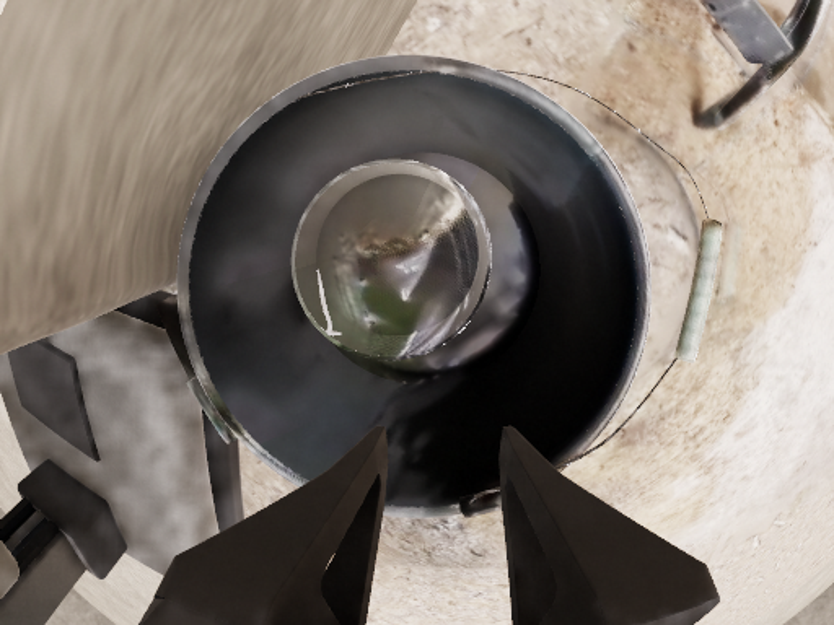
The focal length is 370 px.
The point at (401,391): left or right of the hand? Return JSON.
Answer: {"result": "left"}
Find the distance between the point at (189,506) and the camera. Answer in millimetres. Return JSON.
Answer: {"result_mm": 348}
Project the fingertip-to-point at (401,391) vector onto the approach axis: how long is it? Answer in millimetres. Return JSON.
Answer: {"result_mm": 218}
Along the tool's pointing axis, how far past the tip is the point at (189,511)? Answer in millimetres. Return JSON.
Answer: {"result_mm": 119}
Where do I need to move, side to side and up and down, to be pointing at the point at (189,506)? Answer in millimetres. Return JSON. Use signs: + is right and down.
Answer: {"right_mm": -289, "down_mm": 272}
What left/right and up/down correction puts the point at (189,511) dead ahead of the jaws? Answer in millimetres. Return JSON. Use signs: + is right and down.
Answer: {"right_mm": -292, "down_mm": 281}
